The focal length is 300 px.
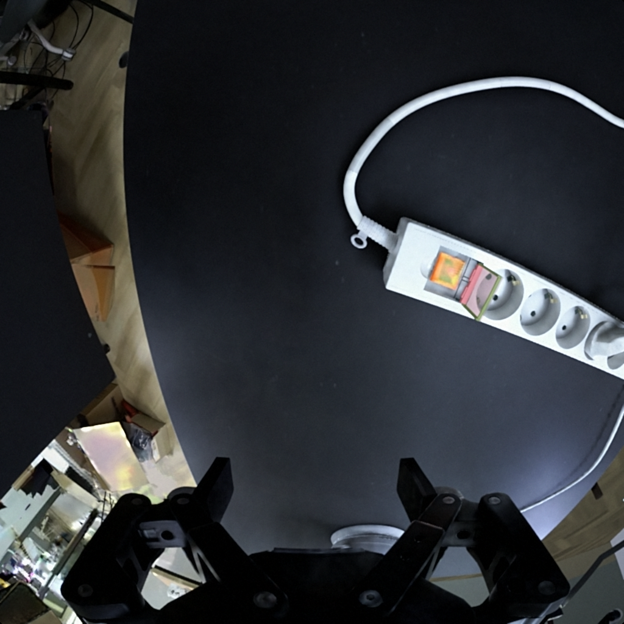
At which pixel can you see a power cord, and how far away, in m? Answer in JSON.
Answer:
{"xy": [585, 473], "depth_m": 0.271}

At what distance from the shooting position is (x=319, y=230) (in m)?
0.233

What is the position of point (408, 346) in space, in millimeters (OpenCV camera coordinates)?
(86, 31, 259)

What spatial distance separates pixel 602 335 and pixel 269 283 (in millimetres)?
300

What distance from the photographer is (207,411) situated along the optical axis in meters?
0.338

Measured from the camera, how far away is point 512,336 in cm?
23.7

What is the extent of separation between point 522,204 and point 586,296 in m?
0.119

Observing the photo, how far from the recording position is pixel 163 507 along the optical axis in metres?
0.092

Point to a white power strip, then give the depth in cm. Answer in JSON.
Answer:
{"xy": [565, 317], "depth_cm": 19.9}

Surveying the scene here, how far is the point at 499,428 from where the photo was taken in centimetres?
27.9

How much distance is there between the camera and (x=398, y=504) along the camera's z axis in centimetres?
35.8

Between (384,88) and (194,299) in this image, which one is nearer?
(384,88)

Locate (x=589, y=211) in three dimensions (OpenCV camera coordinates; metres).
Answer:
(0.246, -0.089, 0.178)

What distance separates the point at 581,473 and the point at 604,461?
0.047 m

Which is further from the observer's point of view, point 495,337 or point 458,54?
point 495,337

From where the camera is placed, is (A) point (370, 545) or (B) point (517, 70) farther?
(A) point (370, 545)

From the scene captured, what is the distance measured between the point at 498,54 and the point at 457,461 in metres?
0.420

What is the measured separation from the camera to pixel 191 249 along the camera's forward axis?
25.8cm

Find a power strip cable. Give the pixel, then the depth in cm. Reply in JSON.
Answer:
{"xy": [417, 102], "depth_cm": 17.4}

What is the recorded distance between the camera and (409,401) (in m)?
0.283
